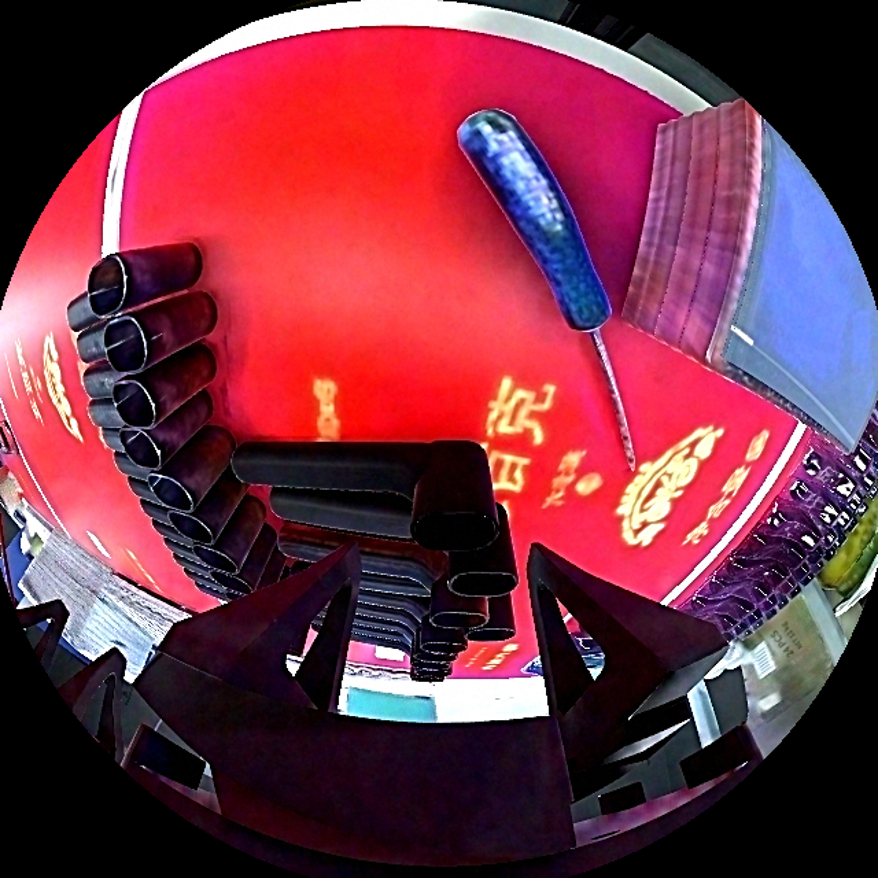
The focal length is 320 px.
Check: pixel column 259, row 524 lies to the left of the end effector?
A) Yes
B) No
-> A) Yes
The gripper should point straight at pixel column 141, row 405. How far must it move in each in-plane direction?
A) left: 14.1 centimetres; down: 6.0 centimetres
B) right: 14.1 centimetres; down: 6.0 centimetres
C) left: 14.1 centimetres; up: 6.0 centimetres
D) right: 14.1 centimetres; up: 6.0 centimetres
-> C) left: 14.1 centimetres; up: 6.0 centimetres
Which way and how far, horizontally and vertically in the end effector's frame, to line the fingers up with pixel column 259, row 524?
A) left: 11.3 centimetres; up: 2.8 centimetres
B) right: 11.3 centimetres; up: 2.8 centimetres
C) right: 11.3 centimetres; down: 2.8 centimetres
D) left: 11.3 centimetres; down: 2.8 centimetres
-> D) left: 11.3 centimetres; down: 2.8 centimetres
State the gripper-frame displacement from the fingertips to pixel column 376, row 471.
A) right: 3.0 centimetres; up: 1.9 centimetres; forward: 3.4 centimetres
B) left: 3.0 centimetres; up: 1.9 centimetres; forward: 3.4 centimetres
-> B) left: 3.0 centimetres; up: 1.9 centimetres; forward: 3.4 centimetres
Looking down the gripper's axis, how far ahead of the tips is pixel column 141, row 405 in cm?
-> 0.9 centimetres
